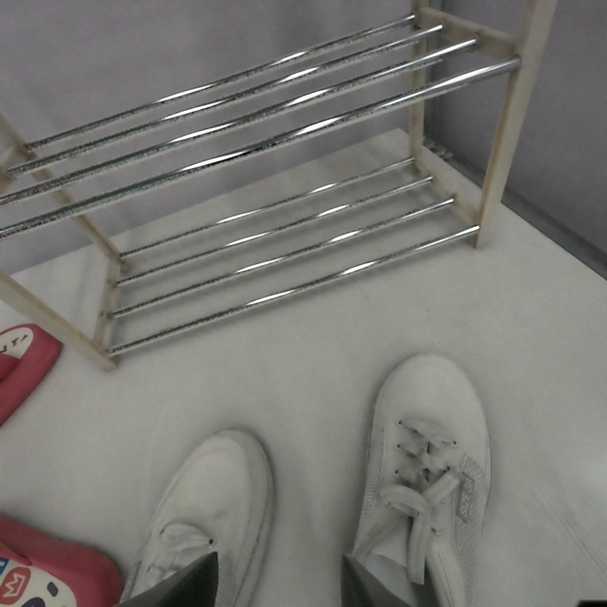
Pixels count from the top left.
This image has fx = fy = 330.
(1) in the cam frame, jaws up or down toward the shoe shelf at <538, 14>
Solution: Up.
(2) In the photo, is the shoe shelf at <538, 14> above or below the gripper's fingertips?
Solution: Above.
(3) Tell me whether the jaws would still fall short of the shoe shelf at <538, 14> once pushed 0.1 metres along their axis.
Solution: Yes.
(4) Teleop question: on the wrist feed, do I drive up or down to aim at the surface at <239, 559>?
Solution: Down.
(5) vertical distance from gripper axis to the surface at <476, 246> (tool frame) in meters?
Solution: 0.057 metres up.
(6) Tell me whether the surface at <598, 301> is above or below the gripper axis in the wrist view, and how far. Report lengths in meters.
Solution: 0.015 metres up.
